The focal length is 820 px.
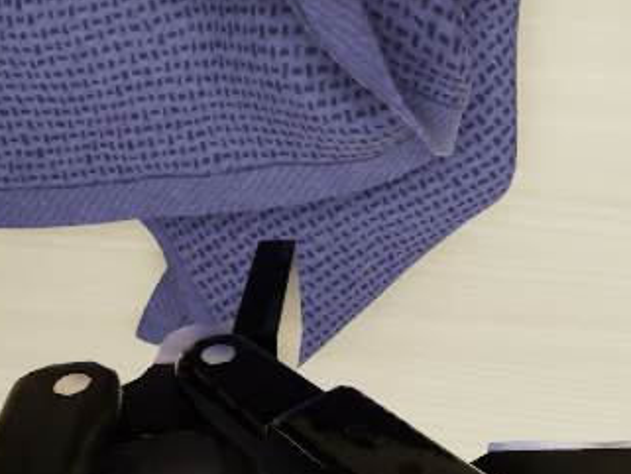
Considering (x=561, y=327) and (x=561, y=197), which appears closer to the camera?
(x=561, y=197)

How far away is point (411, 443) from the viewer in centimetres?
8.9

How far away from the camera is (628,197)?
0.285m

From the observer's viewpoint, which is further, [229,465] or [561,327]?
[561,327]

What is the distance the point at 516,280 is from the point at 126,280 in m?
0.142

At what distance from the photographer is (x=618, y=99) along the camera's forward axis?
269 mm

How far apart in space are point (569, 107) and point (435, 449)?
20.8 cm

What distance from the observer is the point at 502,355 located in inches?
12.44

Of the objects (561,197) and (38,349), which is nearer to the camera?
(561,197)

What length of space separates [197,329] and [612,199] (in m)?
0.199

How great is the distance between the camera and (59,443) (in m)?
0.099

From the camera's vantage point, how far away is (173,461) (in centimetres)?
11.3

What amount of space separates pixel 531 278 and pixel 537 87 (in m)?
0.073

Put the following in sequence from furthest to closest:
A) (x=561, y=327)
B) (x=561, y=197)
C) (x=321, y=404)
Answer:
(x=561, y=327), (x=561, y=197), (x=321, y=404)

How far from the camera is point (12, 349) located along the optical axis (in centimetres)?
31.9

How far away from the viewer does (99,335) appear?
0.316 metres

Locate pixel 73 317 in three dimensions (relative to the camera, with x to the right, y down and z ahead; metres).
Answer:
(-0.088, 0.029, 0.312)

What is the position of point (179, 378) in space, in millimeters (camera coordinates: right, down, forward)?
(-18, 19, 113)

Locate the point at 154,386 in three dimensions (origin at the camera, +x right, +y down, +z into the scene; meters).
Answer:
(-0.022, 0.021, 0.118)

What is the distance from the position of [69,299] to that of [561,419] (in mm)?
196

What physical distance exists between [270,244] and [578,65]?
0.517ft

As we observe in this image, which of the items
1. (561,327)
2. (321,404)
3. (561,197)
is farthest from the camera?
(561,327)

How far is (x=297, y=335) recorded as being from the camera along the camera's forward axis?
0.155m
